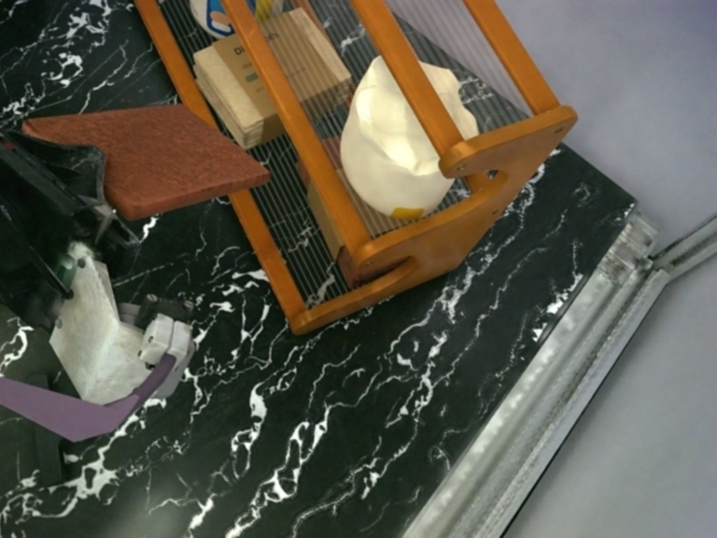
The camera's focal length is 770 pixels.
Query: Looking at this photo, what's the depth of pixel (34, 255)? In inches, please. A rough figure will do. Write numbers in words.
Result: fourteen inches
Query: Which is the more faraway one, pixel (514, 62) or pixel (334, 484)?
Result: pixel (334, 484)
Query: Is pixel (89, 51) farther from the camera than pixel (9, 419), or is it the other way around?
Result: pixel (89, 51)
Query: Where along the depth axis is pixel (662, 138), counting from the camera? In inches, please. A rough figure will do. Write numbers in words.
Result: thirty-four inches
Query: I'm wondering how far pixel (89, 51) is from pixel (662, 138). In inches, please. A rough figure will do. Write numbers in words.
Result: twenty-five inches
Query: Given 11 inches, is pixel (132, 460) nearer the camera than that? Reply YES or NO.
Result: NO
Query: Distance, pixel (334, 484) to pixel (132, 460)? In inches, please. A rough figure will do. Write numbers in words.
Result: seven inches
